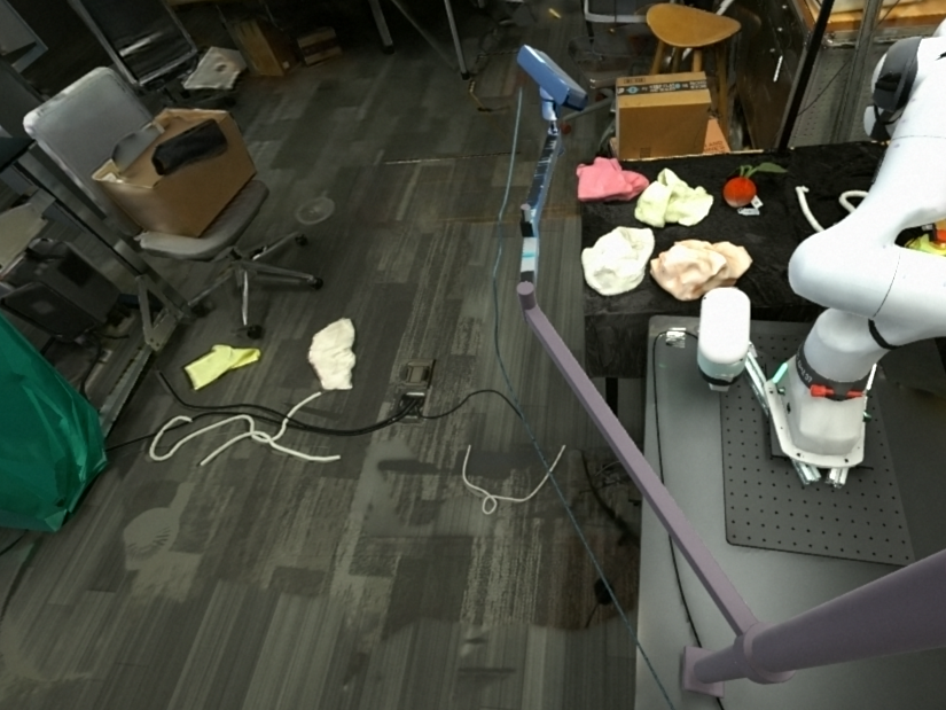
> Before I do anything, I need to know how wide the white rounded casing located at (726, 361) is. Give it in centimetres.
approximately 8.5 centimetres
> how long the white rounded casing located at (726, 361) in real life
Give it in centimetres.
approximately 20.2 centimetres
